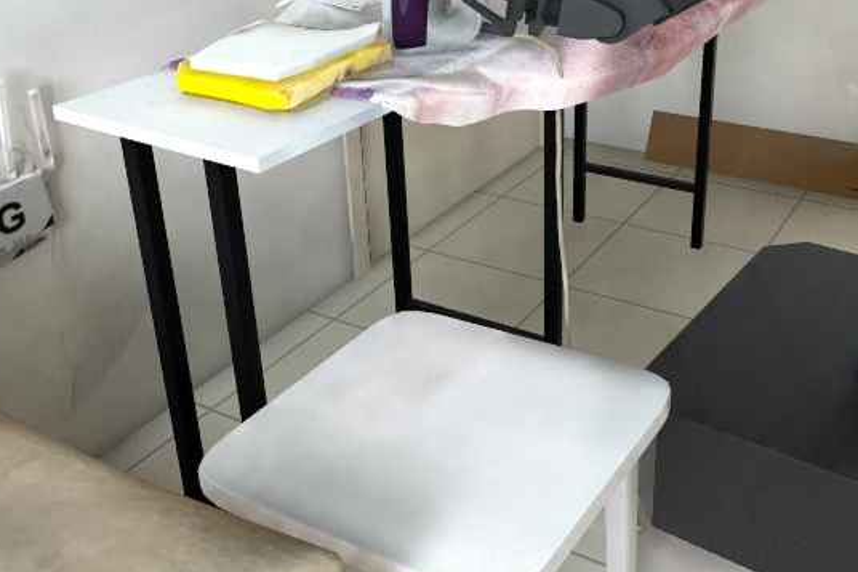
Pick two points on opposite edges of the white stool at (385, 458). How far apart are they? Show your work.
Physical size ≈ 49.7 cm
Edges: (245, 421), (636, 524)
Apparent size = sqrt((636 - 245)^2 + (524 - 421)^2) = 404 px
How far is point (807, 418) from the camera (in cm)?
132.9
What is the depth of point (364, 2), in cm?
144.6
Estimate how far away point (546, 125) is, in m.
1.516
